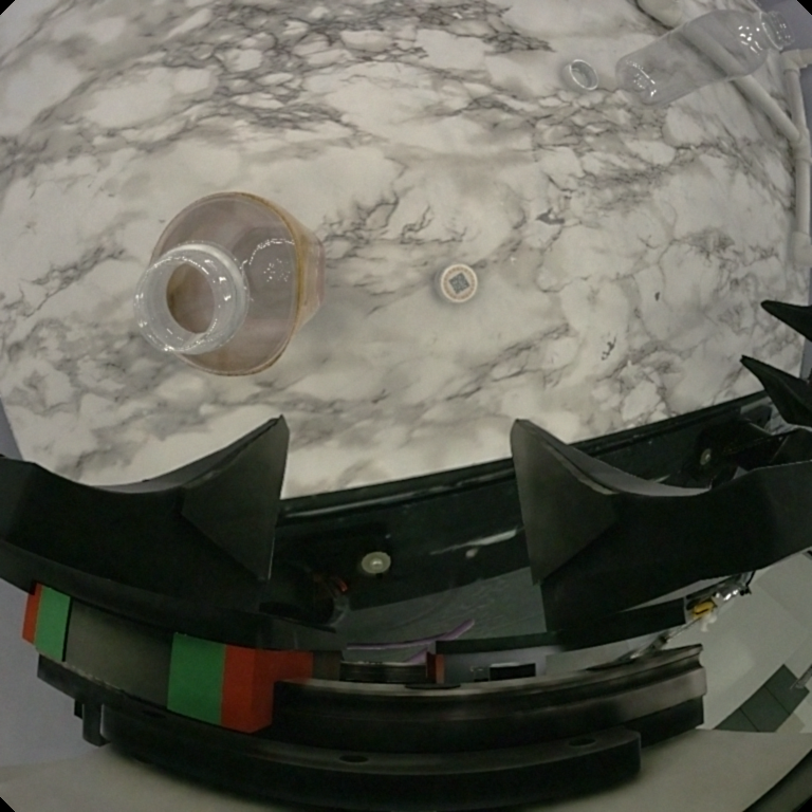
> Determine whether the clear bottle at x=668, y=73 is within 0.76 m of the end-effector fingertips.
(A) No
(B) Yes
(B) Yes
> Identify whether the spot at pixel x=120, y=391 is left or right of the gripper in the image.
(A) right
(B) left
(B) left
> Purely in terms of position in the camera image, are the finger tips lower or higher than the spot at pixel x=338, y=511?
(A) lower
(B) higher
(B) higher
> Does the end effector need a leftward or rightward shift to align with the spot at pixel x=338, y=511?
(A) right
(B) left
(B) left
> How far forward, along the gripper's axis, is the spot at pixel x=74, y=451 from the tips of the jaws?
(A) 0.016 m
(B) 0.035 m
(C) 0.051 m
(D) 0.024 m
(B) 0.035 m
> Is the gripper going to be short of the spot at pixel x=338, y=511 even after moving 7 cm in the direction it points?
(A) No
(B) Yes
(A) No
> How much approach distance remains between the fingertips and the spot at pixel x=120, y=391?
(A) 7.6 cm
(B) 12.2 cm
(A) 7.6 cm
